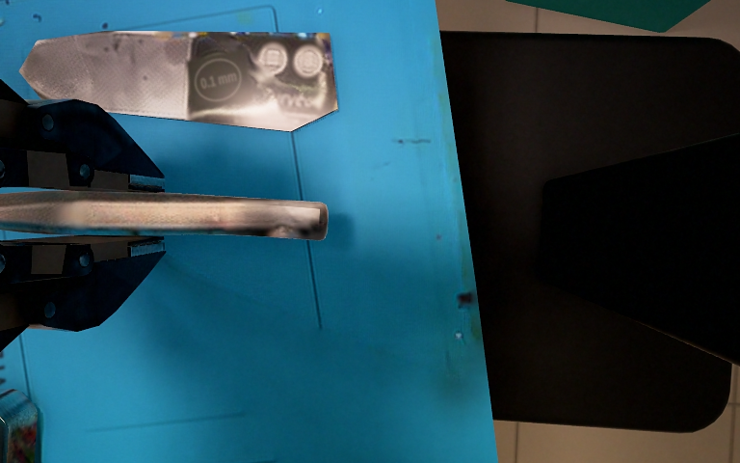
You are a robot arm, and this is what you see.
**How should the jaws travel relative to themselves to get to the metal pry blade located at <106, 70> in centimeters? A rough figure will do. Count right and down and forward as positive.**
[-2, -5, +2]

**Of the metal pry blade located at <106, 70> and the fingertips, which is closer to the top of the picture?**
the metal pry blade located at <106, 70>

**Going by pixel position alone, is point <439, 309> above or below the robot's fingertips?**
below

